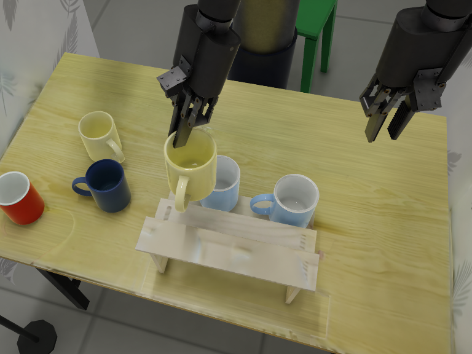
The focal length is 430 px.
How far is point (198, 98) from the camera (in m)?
0.570
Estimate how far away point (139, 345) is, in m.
1.507
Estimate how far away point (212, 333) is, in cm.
151.3
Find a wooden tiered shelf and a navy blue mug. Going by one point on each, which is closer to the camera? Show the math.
Wooden tiered shelf: pixel (294, 258), depth ≈ 70.0 cm
Navy blue mug: pixel (102, 171), depth ≈ 93.3 cm
Depths: 70.0 < 93.3
Answer: wooden tiered shelf
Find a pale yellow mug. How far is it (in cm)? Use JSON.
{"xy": [198, 161], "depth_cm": 73.6}
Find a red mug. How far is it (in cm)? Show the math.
Location: (3, 190)
Opposite edges: (0, 175), (34, 221)
Apparent size = √((34 - 0)² + (221 - 175)²) = 57 px
True size ≈ 12.0 cm
Distance = focal length × true size / apparent size = 430 × 12.0 / 57 = 90.5 cm
